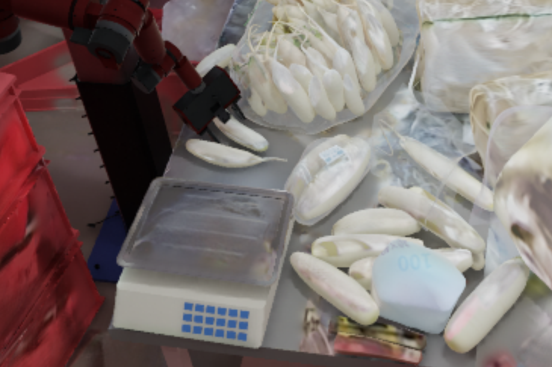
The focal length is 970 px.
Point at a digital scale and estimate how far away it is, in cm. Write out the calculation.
Pixel: (224, 245)
Edges: (121, 246), (281, 271)
Apparent size = √((281 − 121)² + (271 − 246)²) = 162 px
Actual size ≈ 35.3 cm
Depth = focal length × actual size ÷ apparent size = 970 × 35.3 ÷ 162 = 211.4 cm
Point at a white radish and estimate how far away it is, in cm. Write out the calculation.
Pixel: (380, 222)
Edges: (337, 221), (418, 223)
Apparent size = √((418 − 337)² + (223 − 221)²) = 81 px
Actual size ≈ 17.6 cm
Depth = focal length × actual size ÷ apparent size = 970 × 17.6 ÷ 81 = 210.8 cm
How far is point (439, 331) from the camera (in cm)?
194.3
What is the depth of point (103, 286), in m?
3.101
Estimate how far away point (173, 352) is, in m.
2.110
